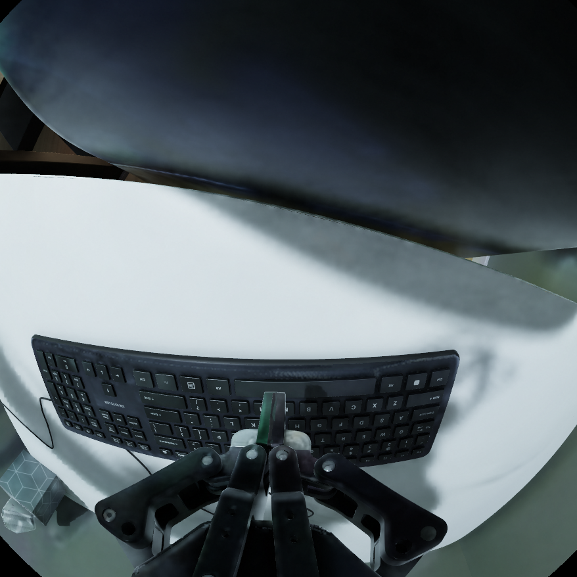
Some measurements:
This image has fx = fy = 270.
Question: How far away from the viewer does the spot at column 229, row 198 sit (centimeters)? Answer in JSON.
Answer: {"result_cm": 17.6}

Question: Using depth, how far is the spot at column 188, row 98 from the spot at column 151, row 62 (centimeters)? Answer in JSON.
Answer: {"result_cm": 2.3}

Question: Any idea how far the spot at column 497, row 405 is from the spot at column 280, row 301 (centimeters)? Answer in JSON.
Answer: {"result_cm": 30.1}

Question: Would you say the spot at column 188, row 98 or the spot at column 280, row 301 is farther from the camera? Answer in JSON.
Answer: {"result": "spot at column 280, row 301"}

